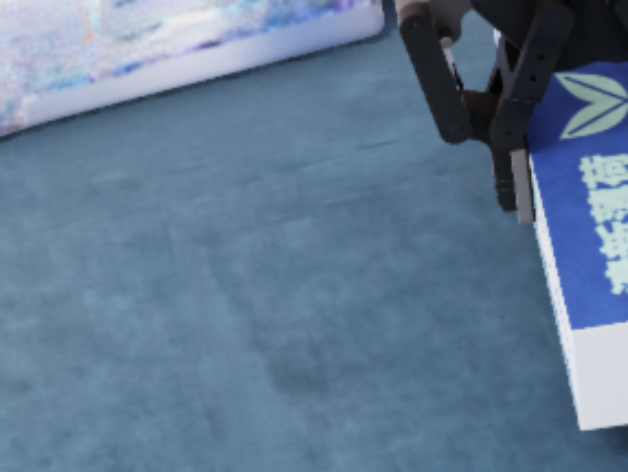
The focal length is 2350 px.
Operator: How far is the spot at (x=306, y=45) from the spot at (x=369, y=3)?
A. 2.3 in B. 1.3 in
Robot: B
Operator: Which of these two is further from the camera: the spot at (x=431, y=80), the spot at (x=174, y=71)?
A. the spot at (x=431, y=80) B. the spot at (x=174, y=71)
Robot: B
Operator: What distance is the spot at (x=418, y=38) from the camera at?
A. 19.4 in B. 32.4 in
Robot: B
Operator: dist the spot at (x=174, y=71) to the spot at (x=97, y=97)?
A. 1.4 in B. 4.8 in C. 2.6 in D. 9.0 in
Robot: A
